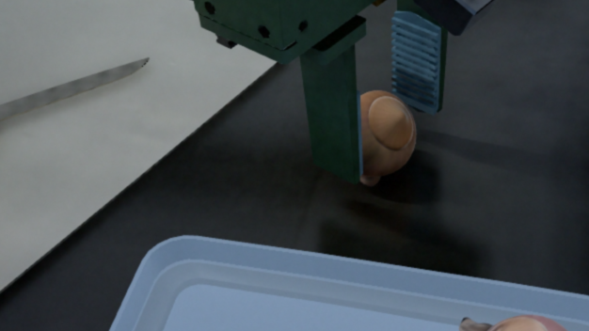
[request] The knife at (23, 103) and point (112, 28): distance? Roughly is fine. Answer in a sentence.
[reply] The estimated distance from point (112, 28) to the knife at (23, 103) is 0.08 m.
[request] whats closer to the camera point (214, 81) or point (464, 221)
Answer in a sentence.
[reply] Checking point (214, 81) against point (464, 221), the one with less depth is point (464, 221).
[request] How far does point (42, 299) sit from point (275, 145)? Roughly is fine. Answer in a sentence.
[reply] The segment joining point (275, 145) and point (42, 299) has a length of 0.13 m.
[request] Q: distance between point (539, 182) and point (181, 109)? Roughly is fine. Answer in a sentence.
[reply] Point (181, 109) lies at a distance from point (539, 182) of about 0.18 m.
[request] Under 0.2 m from the camera, the knife at (23, 103)? Reply YES or NO.
[reply] NO.
[request] What's the camera depth reading for point (539, 182)? Roughly is fine. Answer in a sentence.
[reply] Measured from the camera, point (539, 182) is 0.42 m away.
